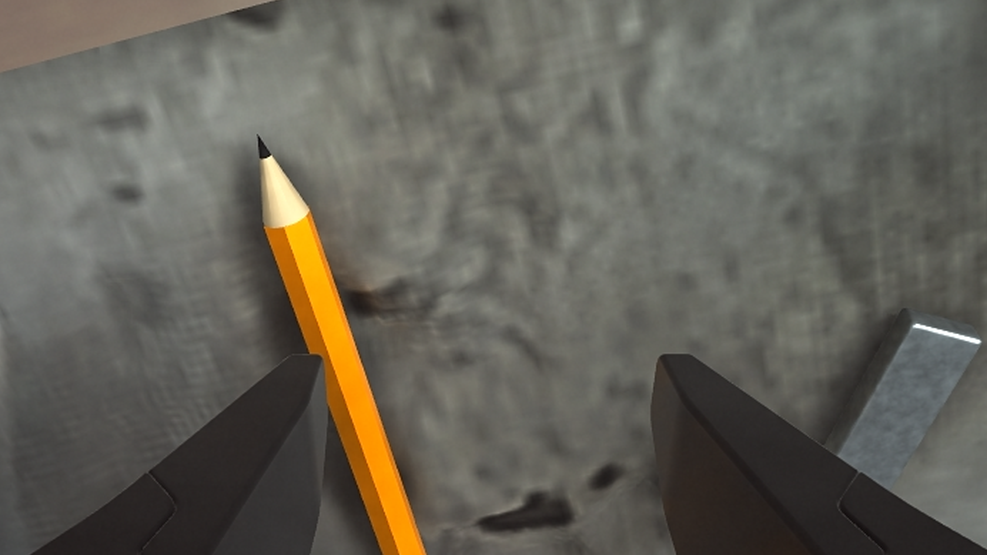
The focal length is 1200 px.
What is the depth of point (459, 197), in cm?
20.2
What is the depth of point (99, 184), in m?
0.198
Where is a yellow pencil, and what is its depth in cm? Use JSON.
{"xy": [357, 428], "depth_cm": 21.5}
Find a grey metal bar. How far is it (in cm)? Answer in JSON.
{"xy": [875, 418], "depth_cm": 21.7}
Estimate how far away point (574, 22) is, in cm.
18.4
